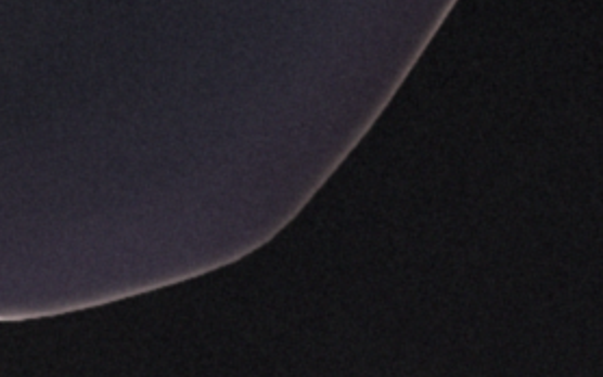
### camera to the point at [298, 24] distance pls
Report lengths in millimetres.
approximately 468 mm

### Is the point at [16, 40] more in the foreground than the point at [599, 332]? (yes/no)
yes

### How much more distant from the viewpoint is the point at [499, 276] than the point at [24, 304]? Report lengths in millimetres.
approximately 98 mm

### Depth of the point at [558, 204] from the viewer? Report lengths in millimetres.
approximately 570 mm

